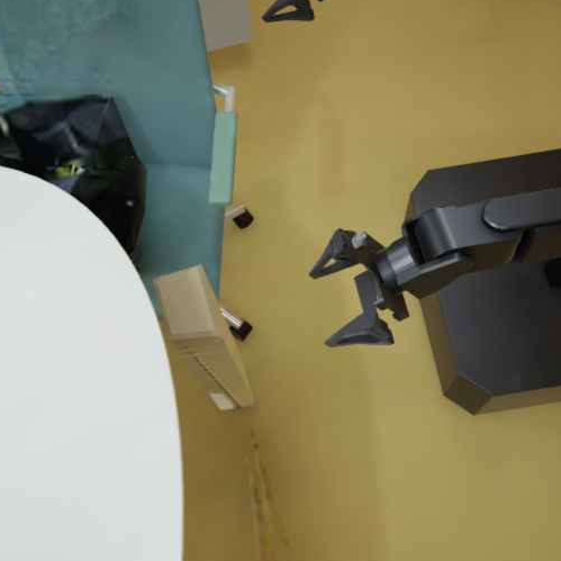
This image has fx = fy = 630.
The distance from the point at (516, 170) to the light tan block near (178, 295) is 3.2 feet.
The point at (18, 136) and the point at (77, 146) sit about 0.4 feet from each other.
Measured from the camera, the closer of the point at (33, 243) and the point at (77, 146) is the point at (33, 243).
The camera is separated from the light tan block near (178, 295) by 3.8 feet.
The point at (128, 214) sits 4.5 feet from the camera.
In this photo, of the point at (553, 159) and the point at (18, 136), the more distant one is the point at (553, 159).
